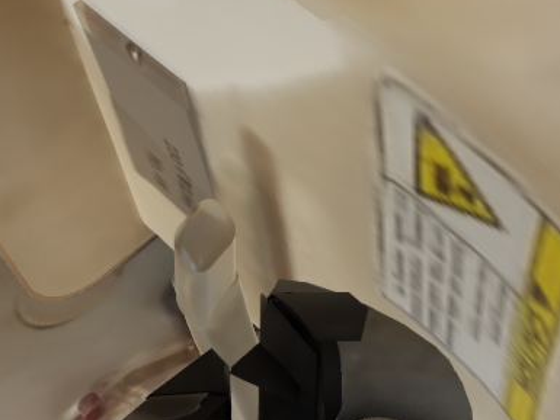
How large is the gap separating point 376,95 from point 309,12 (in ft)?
0.05

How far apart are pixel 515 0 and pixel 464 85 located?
0.039ft

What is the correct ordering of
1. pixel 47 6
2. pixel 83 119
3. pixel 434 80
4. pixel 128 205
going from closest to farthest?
pixel 434 80, pixel 47 6, pixel 83 119, pixel 128 205

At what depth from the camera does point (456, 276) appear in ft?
0.56

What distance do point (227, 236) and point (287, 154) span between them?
1.9cm

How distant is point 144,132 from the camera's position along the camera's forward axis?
0.24m

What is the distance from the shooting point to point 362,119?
161 mm

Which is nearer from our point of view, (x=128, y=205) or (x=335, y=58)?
(x=335, y=58)

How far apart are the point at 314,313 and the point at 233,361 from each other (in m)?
0.07

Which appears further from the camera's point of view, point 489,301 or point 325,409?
point 489,301

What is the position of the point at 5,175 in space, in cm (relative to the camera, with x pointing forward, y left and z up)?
(24.2, 6.1, 0.8)

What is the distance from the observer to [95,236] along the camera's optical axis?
0.28 metres

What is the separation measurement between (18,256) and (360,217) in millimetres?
110

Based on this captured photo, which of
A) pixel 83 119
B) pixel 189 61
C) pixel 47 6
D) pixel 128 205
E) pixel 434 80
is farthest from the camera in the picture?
pixel 128 205

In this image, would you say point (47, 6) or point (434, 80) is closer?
point (434, 80)

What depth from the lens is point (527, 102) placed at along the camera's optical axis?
136mm

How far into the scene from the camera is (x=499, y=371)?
0.18m

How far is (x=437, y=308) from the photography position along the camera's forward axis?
18.6cm

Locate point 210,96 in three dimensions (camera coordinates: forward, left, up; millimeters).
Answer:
(195, 12, 20)

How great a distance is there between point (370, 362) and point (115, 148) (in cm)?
13.2

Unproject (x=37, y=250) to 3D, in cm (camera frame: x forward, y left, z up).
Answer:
(26.8, 5.9, -1.0)

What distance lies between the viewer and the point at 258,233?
226mm

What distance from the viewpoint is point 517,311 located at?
0.16 m
